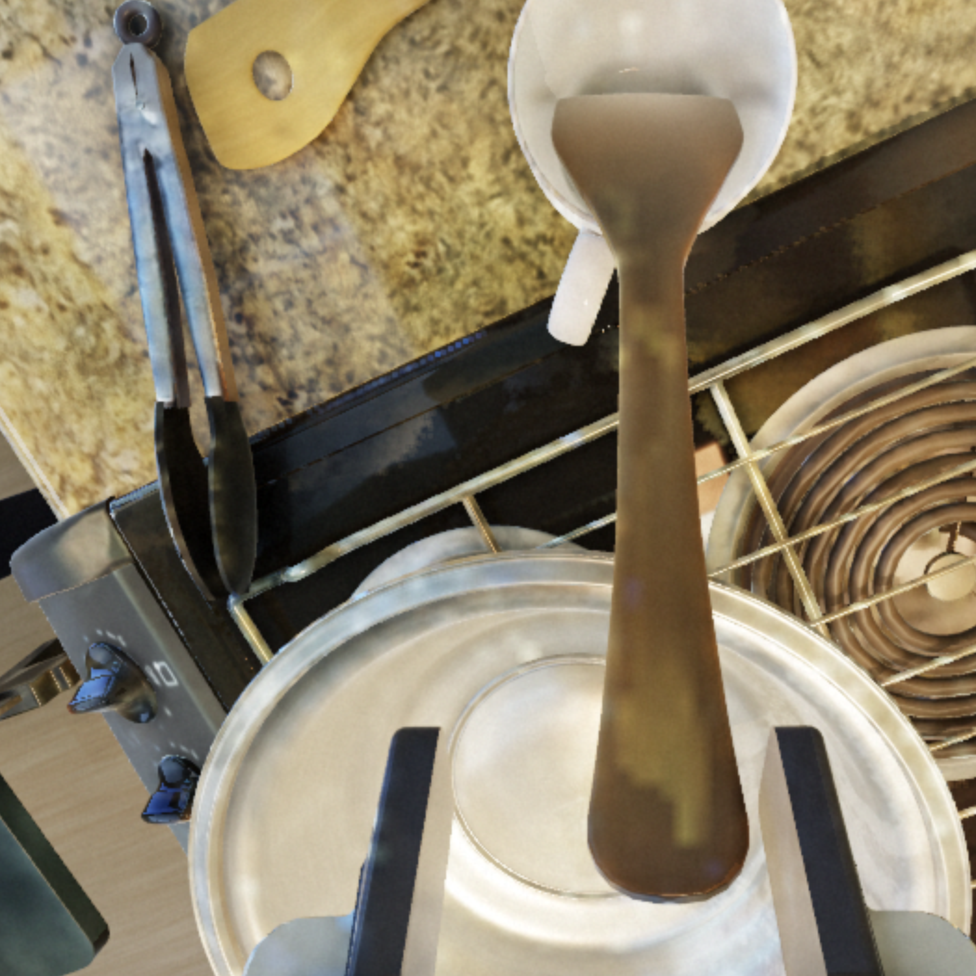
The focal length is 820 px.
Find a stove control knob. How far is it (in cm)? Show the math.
Pixel: (127, 681)
Endpoints: (112, 710), (121, 650)
Apparent span = sqrt((121 - 112)**2 + (710 - 650)**2) = 61 px
True span ~ 3.2 cm
Depth = focal length * true span / apparent span = 820 * 3.2 / 61 = 43.0 cm
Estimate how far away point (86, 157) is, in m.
0.380
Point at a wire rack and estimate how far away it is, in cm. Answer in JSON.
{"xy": [813, 331], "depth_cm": 35.2}
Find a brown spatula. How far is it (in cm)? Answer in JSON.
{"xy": [675, 744], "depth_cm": 12.5}
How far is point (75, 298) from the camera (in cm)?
39.8
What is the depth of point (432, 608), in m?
0.230
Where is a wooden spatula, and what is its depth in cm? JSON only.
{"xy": [309, 19], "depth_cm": 35.6}
